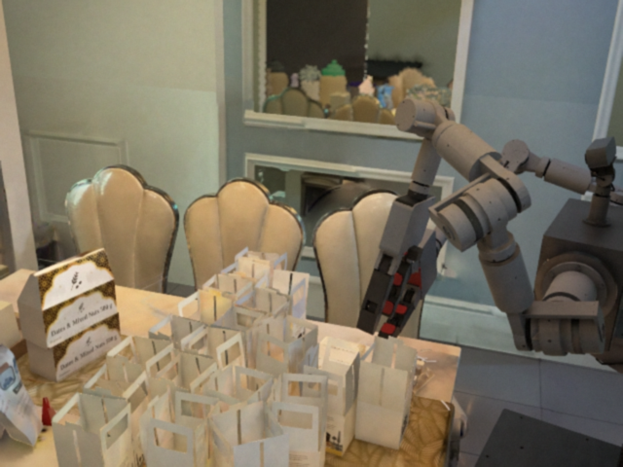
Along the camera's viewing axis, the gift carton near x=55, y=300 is 5.2 feet out.
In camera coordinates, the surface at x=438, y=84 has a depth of 9.4 feet.
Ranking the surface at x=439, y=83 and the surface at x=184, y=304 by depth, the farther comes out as the surface at x=439, y=83.
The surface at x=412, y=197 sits 4.5 feet from the camera.
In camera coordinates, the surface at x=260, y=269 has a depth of 6.1 feet.
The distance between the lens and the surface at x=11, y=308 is 5.6 feet.
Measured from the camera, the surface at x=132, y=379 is 4.5 feet away.
